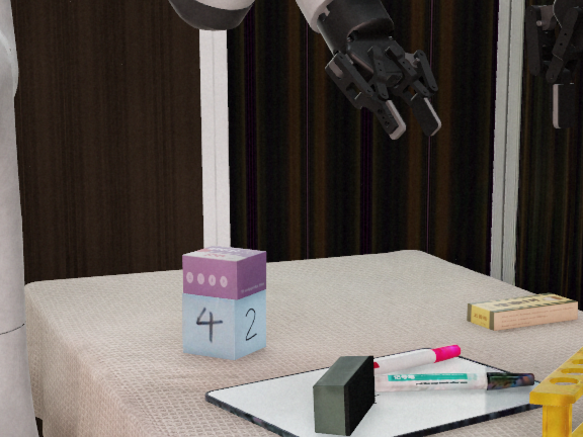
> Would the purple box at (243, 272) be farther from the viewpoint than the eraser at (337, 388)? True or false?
True
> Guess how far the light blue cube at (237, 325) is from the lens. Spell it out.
Five feet
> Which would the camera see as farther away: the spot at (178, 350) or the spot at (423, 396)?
The spot at (178, 350)
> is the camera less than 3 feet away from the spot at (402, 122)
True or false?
False
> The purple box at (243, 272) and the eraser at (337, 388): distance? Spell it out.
One foot
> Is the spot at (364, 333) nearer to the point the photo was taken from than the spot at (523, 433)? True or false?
False
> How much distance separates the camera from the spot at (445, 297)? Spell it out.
Six feet
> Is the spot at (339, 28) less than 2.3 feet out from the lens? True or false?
False
